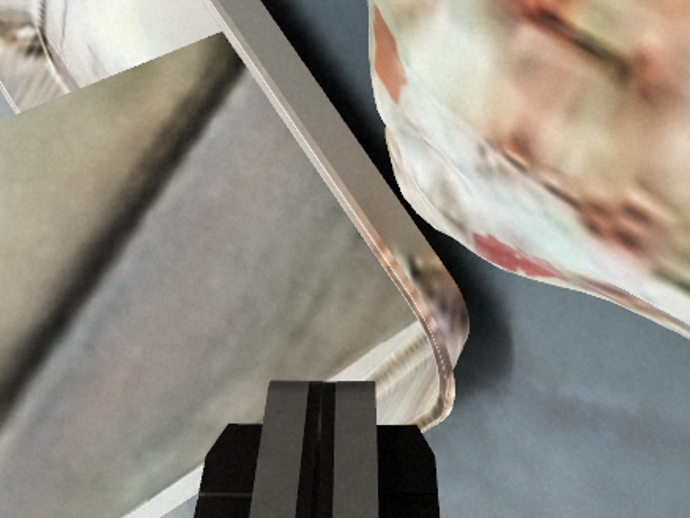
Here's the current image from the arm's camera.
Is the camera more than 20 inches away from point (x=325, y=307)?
No

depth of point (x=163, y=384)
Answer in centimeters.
In this image, the depth of point (x=163, y=384) is roughly 25.3 centimeters.

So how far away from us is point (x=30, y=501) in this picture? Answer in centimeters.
The estimated depth of point (x=30, y=501) from the camera is 23.1 centimeters.

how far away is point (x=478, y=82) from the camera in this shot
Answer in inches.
Point (x=478, y=82) is at a depth of 7.6 inches.

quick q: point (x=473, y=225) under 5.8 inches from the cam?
No

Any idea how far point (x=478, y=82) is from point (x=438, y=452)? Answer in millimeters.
The Euclidean distance from point (x=478, y=82) to point (x=438, y=452) measures 183 millimeters.

